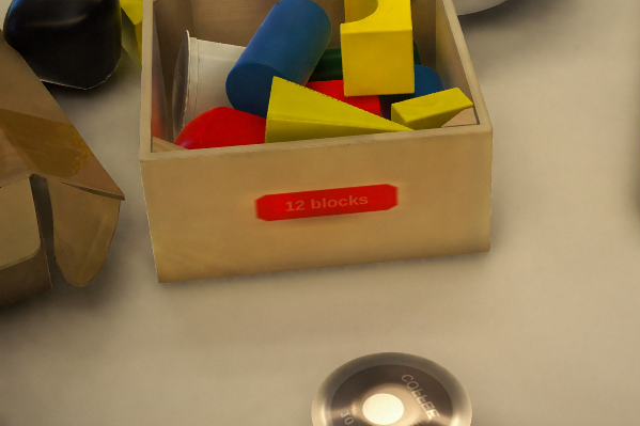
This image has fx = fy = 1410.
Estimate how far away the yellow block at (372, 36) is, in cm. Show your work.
True size ~ 2.9 cm
Edge pixels: (341, 38), (412, 35)
Size in pixels = sqrt((412 - 341)**2 + (38 - 35)**2) = 71 px
Distance = focal length * true size / size in pixels = 1410 * 2.9 / 71 = 57.6 cm
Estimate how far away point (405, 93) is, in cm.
58.9
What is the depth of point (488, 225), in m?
0.56
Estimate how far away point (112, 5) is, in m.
0.64
